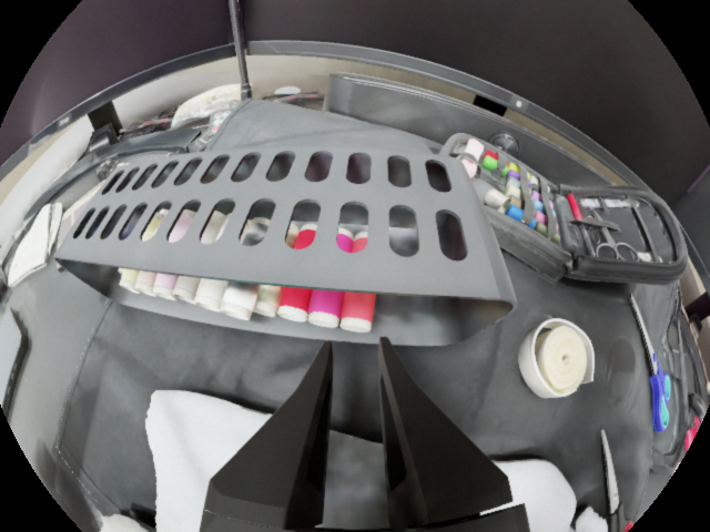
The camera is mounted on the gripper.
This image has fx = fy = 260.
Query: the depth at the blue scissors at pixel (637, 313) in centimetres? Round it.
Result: 15
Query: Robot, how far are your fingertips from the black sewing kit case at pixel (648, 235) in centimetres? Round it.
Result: 26
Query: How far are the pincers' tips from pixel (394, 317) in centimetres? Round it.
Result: 5
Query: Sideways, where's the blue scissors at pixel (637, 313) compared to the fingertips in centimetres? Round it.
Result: 29 to the right
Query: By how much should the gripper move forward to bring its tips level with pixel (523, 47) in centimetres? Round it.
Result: 17
